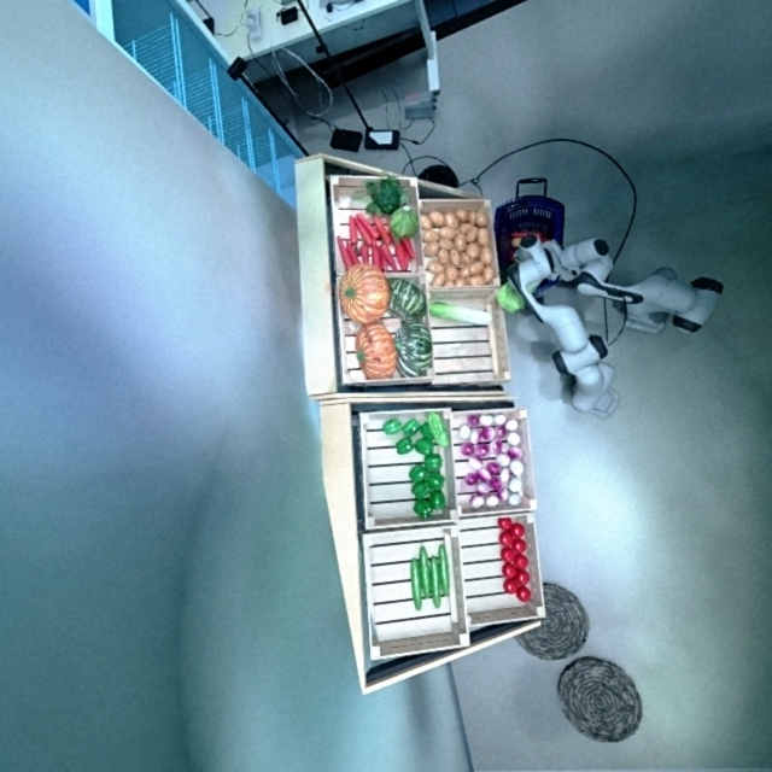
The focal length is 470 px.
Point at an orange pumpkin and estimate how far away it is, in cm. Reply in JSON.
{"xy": [370, 346], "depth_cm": 176.9}
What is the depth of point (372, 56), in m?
2.970
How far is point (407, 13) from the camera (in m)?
2.577
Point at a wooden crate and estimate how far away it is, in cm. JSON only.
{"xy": [386, 610], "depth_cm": 182.4}
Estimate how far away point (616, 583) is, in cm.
234.5
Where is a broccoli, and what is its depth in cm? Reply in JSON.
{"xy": [392, 194], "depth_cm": 197.3}
